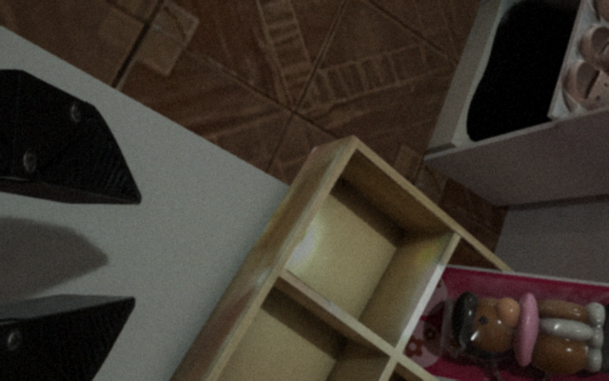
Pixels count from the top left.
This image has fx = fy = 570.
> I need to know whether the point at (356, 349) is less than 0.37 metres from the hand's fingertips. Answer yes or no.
Yes
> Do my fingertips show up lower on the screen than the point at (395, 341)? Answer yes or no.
No
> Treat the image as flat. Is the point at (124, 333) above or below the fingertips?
Below
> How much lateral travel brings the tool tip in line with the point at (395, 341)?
10.4 centimetres right
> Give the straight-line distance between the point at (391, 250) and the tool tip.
About 17.7 centimetres
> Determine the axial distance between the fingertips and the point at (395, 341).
About 9.2 centimetres
